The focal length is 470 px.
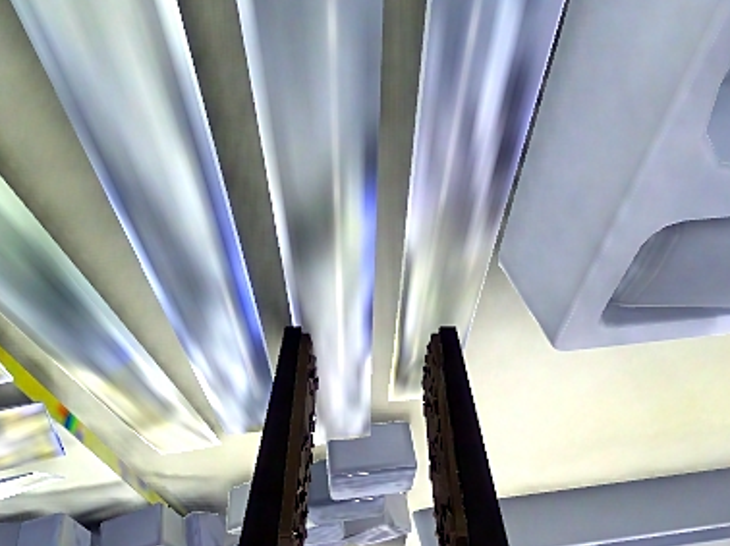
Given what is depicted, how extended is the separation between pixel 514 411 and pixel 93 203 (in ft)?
0.527

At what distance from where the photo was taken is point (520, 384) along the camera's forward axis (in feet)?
0.552

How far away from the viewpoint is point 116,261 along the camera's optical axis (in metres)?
0.101

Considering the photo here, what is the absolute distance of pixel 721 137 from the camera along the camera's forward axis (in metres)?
0.069

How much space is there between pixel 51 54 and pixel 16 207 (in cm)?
3.3

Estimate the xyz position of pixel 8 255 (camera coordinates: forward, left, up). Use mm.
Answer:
(87, 67, 3)

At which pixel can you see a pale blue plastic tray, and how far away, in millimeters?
[555,539], 258 millimeters

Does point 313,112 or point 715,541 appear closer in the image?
point 313,112

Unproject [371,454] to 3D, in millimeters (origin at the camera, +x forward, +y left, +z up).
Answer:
(169, -2, -64)

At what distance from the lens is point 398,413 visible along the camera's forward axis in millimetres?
174

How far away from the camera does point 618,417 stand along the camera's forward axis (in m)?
0.202

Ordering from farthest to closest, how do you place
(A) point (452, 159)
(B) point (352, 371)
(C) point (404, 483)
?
(C) point (404, 483) > (B) point (352, 371) > (A) point (452, 159)

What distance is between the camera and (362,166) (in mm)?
82

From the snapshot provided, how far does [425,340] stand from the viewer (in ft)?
0.414

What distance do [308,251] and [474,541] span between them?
0.061 meters

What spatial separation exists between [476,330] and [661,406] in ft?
0.377

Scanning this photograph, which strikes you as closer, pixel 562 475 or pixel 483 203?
pixel 483 203

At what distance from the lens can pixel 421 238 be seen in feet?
0.323
